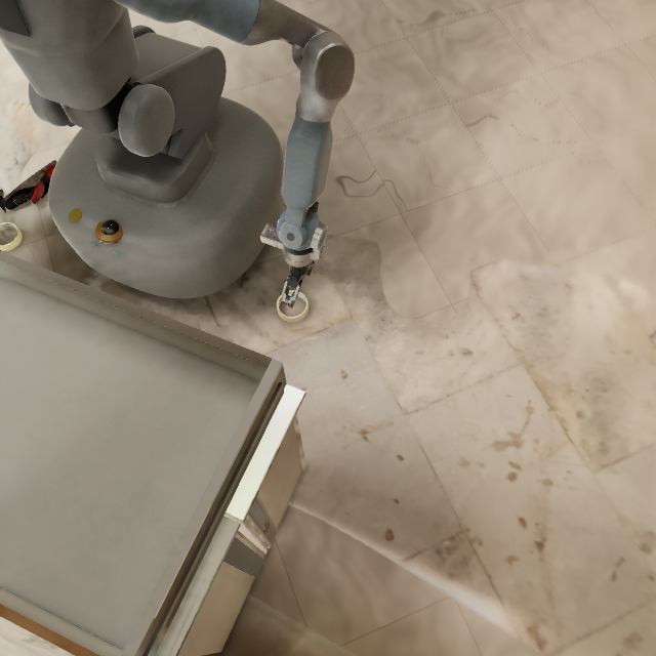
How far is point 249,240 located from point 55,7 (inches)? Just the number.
28.3
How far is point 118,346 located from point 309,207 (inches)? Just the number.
18.4
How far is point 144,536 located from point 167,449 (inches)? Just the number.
5.6
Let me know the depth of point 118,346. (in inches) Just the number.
46.4
